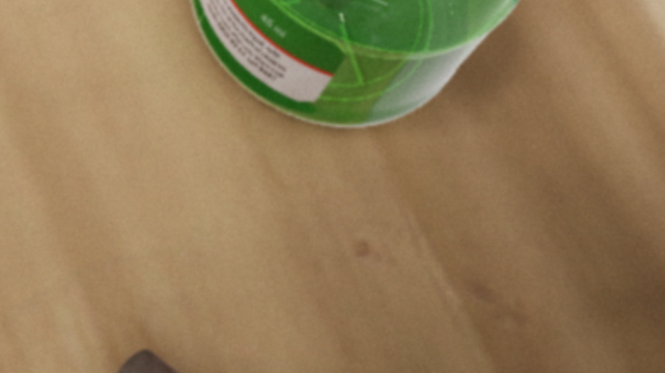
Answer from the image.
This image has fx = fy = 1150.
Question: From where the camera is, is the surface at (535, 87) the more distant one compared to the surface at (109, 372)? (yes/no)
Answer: yes

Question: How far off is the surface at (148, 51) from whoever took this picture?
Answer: Its depth is about 17 cm.

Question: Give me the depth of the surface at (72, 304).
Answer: 15 cm or so.

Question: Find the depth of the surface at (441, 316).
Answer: Maybe 17 cm.

